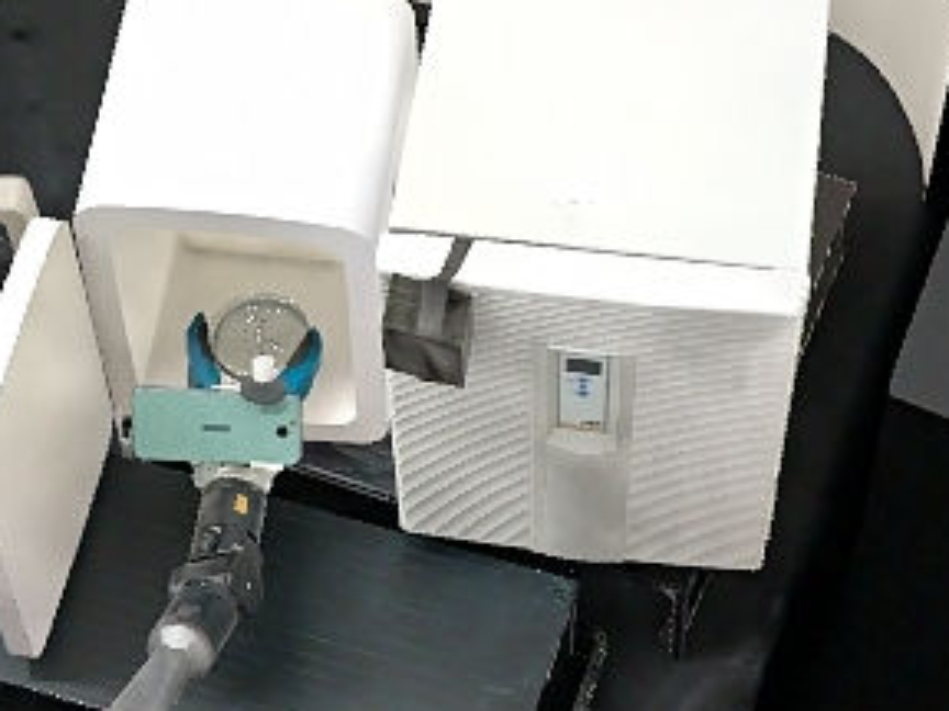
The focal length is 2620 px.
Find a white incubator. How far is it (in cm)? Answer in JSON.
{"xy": [598, 241], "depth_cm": 208.3}
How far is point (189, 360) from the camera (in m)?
2.443
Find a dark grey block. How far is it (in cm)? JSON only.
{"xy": [397, 330], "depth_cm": 203.0}
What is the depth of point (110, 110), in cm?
227.2
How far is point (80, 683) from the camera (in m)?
2.374
